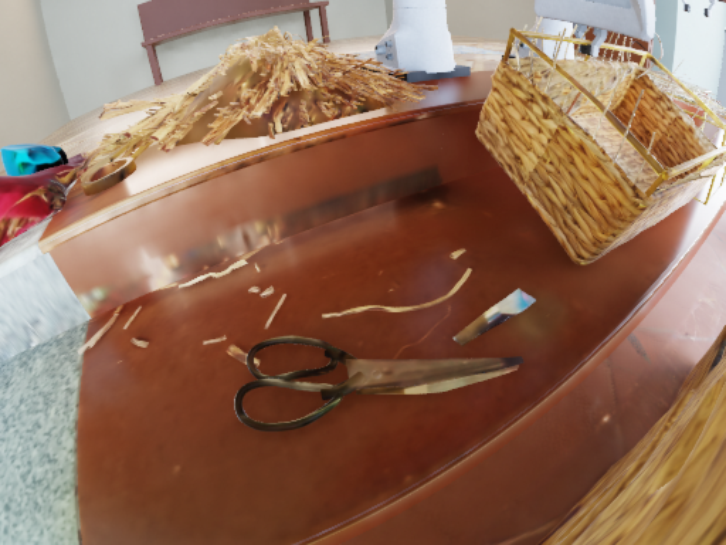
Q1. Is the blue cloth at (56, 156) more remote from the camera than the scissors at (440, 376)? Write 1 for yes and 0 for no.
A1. 1

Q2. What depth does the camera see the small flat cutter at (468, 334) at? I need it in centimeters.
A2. 32.6

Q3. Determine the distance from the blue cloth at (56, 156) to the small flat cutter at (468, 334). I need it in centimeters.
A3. 68.9

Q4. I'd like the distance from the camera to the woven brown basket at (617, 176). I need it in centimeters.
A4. 29.0

